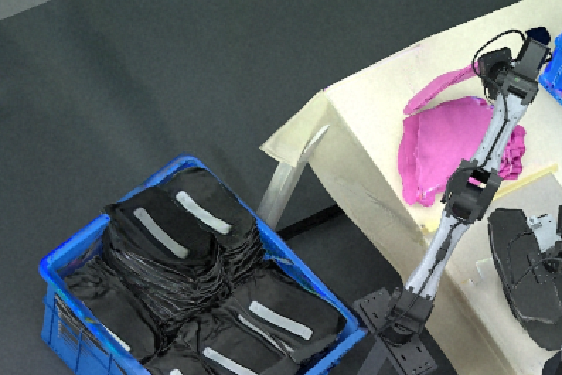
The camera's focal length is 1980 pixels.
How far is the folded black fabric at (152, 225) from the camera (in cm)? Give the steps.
True size ≈ 26.7 cm
Edge pixels: (122, 201), (209, 271)
Apparent size = √((209 − 122)² + (271 − 201)²) = 112 px
Depth = focal length × true size / apparent size = 1980 × 26.7 / 112 = 472.0 cm
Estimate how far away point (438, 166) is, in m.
4.380
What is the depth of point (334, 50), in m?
5.376
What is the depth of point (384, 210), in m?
4.417
